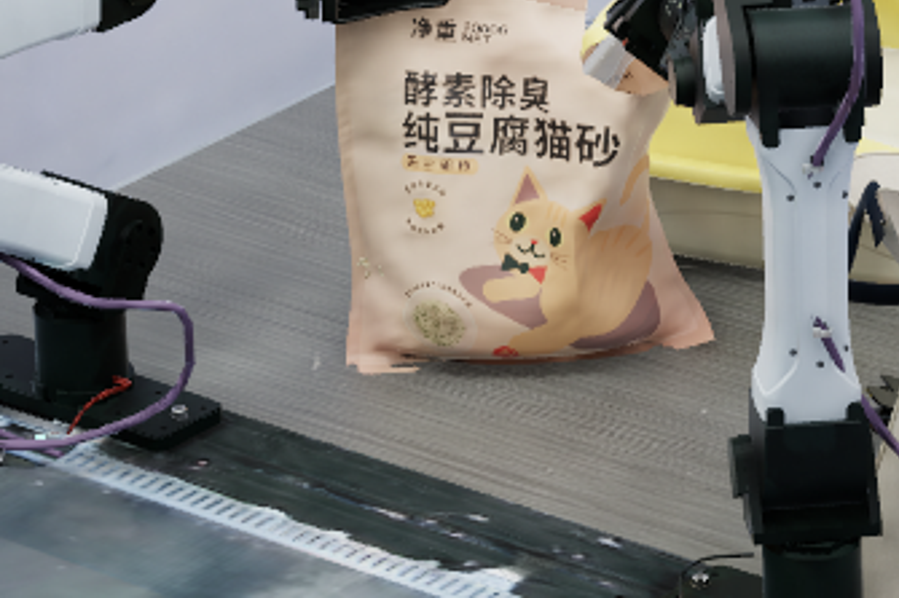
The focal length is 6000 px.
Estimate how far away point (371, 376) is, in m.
4.13
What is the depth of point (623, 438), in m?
4.04
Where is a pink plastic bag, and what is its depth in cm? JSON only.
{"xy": [516, 135], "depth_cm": 410.1}
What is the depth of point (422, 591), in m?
3.83
